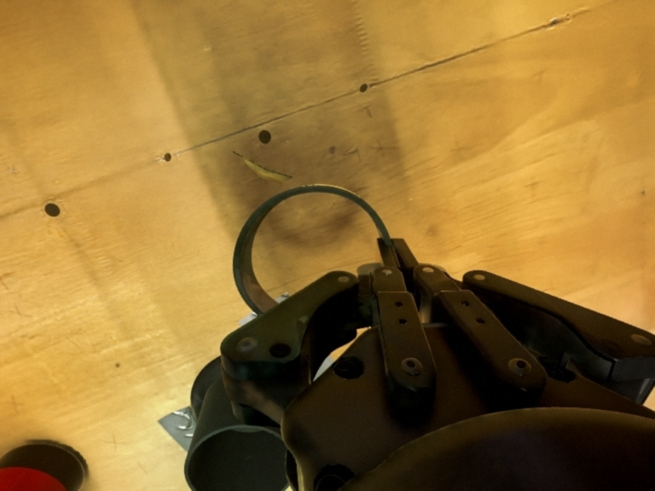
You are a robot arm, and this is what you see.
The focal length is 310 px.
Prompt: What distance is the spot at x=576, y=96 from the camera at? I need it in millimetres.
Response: Maybe 241 mm.

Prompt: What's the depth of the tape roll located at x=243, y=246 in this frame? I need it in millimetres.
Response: I'd say 155 mm.

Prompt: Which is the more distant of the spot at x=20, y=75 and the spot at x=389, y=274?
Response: The farther one is the spot at x=20, y=75.

